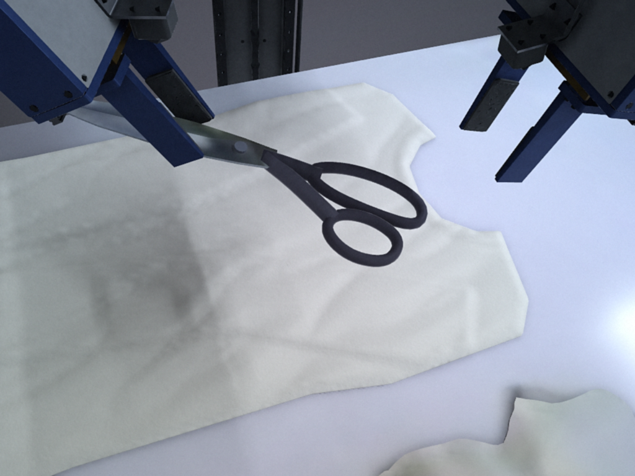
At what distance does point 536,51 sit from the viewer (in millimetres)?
428

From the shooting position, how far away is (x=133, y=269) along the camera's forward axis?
0.620 m

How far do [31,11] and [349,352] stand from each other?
0.376 meters

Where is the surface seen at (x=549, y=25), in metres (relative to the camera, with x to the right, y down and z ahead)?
(0.155, -0.142, 0.433)

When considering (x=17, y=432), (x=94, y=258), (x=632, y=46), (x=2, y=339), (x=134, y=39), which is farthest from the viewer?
(x=94, y=258)

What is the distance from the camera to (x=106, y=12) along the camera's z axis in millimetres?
389

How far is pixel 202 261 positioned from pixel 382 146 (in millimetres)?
257

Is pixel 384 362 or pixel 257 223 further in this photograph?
pixel 257 223

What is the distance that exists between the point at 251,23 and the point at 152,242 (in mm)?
615

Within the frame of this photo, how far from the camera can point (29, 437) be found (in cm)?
52.0

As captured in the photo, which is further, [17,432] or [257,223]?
[257,223]

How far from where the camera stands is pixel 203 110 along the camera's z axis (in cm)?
48.5

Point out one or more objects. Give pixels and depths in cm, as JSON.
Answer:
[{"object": "black handled scissors", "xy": [356, 211], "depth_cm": 48.6}]

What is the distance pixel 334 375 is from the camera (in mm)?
570

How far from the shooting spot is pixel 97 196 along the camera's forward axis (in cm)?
67.4

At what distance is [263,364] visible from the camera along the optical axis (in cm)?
57.3

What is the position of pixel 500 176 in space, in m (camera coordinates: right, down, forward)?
(0.140, -0.047, 0.494)

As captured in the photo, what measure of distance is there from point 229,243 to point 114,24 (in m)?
0.292
